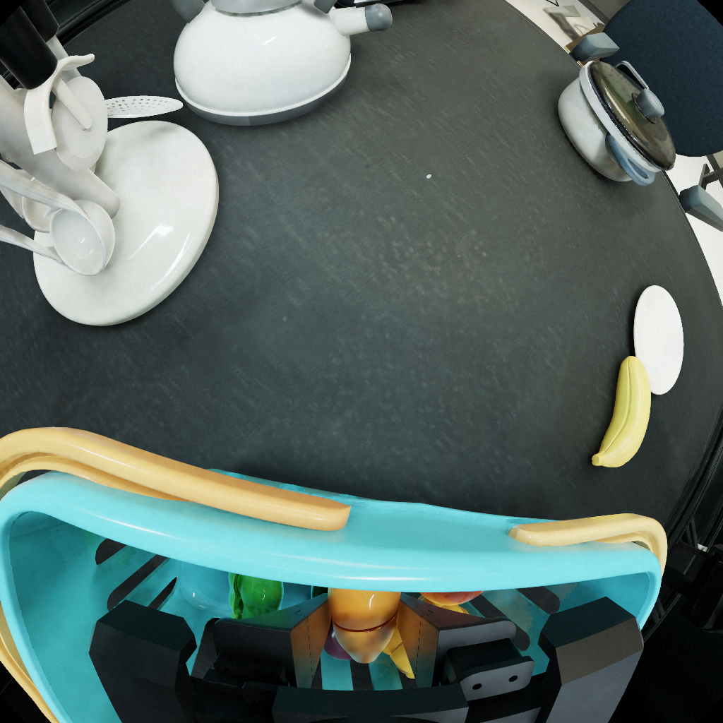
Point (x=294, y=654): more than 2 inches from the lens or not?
yes
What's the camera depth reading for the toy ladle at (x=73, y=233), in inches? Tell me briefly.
Looks like 4.8 inches.
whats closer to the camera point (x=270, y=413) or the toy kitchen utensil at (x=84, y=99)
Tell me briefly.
The toy kitchen utensil at (x=84, y=99) is closest.
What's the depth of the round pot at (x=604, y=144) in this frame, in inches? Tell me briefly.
I'd say 7.3 inches.
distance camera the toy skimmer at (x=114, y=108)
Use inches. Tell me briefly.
That's 4.4 inches.
